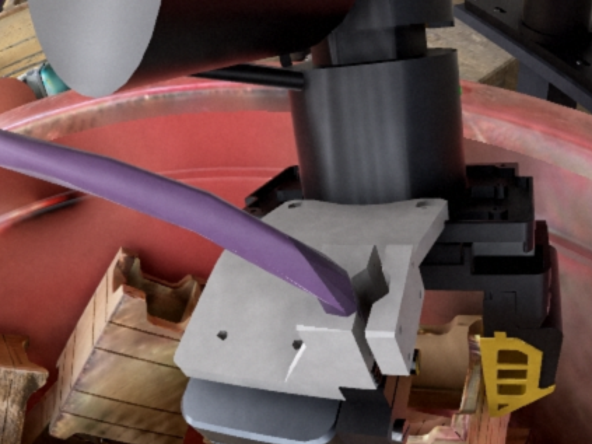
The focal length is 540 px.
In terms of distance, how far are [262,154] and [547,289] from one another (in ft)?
0.634

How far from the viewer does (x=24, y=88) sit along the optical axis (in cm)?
79.3

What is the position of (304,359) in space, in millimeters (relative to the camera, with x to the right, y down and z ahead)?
(1, 26, 99)

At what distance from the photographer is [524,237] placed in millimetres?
139

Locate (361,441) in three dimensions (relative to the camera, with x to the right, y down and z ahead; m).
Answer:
(0.013, 0.046, 0.107)

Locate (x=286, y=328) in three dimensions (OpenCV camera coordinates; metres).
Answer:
(-0.003, 0.024, 0.121)

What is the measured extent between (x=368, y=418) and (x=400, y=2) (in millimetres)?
106

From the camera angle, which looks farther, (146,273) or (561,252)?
(146,273)

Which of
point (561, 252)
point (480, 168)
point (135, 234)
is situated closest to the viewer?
point (480, 168)

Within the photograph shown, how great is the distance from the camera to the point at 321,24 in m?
0.119

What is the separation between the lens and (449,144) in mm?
158

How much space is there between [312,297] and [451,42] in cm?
61.1

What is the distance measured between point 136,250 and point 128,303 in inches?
2.64

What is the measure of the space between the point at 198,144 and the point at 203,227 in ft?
0.765

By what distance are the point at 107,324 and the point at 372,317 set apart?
0.234 metres

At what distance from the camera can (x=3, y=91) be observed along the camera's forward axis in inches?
30.89

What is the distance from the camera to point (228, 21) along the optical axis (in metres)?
0.094

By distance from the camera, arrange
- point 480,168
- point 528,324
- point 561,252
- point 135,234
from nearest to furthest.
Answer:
point 528,324 < point 480,168 < point 561,252 < point 135,234

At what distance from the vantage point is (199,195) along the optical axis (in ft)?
0.261

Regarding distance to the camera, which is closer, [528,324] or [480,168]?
[528,324]

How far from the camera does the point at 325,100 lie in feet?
0.499

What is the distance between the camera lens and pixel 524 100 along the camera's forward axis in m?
0.239
